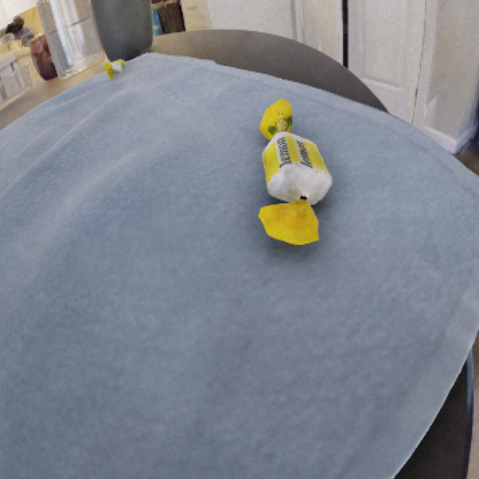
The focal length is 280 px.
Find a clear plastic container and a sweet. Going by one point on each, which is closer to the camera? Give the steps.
Clear plastic container: pixel (3, 90), depth: about 32.4 cm
Sweet: pixel (310, 174), depth: about 7.1 cm
Comparison: 7.1 < 32.4
Closer: sweet
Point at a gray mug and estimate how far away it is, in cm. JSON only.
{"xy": [116, 16], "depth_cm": 26.5}
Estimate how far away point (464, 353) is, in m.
0.042
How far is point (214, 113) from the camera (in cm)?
11.8
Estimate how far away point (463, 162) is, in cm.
130.4
